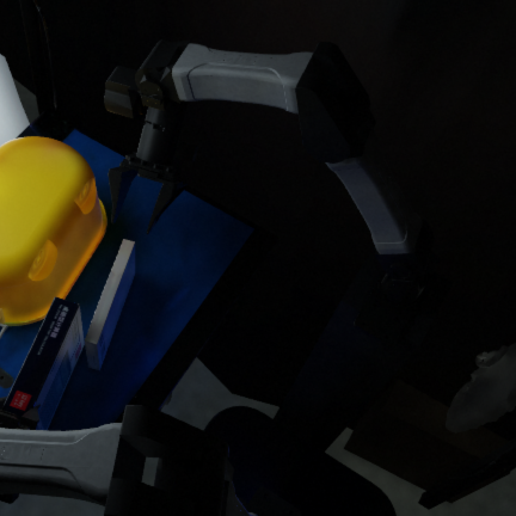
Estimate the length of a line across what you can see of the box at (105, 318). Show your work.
Real size ≈ 19.7 cm
Edge pixels: (88, 365), (133, 241)
Size in the image = √((133 − 88)² + (365 − 241)²) = 132 px
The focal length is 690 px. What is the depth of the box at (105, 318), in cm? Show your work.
Distance from the camera = focal length × real size / size in the image = 690 × 19.7 / 132 = 103.0 cm
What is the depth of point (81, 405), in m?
1.019
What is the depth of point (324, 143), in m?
0.887
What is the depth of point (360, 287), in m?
1.146
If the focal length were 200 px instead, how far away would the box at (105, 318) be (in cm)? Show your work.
Distance from the camera = focal length × real size / size in the image = 200 × 19.7 / 132 = 29.8 cm
